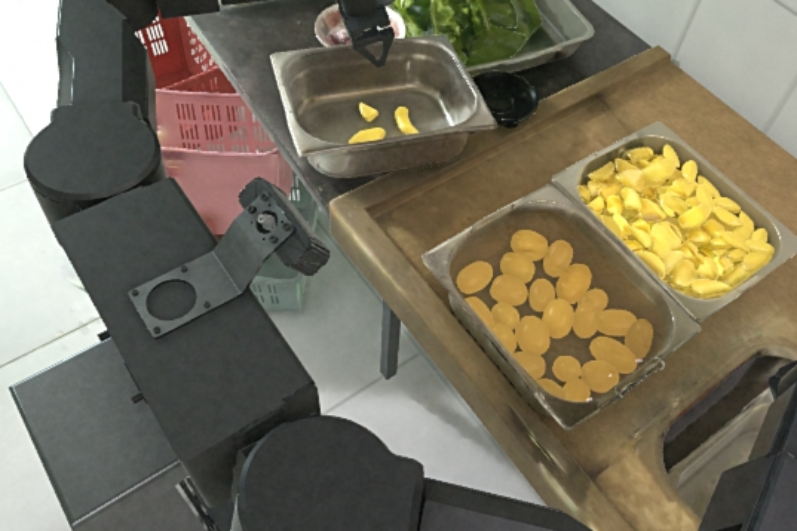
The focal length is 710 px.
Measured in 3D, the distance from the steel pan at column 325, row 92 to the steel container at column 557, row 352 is sixty-six centimetres.
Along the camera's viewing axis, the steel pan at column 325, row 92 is one hundred thirty-one centimetres out.
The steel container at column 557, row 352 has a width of thirty-three centimetres.
